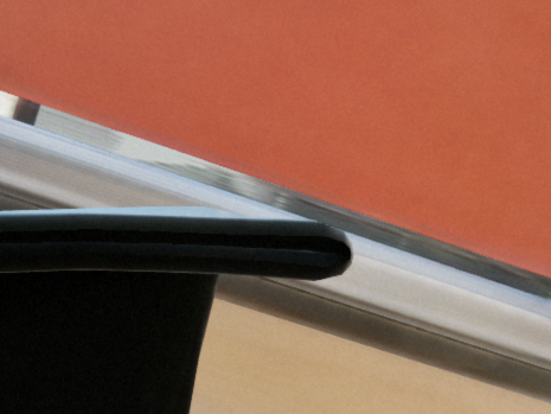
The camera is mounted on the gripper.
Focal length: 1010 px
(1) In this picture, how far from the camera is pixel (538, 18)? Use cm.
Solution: 74.4
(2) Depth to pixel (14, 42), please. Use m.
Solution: 0.697
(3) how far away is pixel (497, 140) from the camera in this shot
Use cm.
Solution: 76.2
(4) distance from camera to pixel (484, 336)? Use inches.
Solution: 29.8
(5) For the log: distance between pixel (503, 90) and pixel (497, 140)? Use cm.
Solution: 3.7
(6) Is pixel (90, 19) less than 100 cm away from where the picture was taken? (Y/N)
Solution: Y
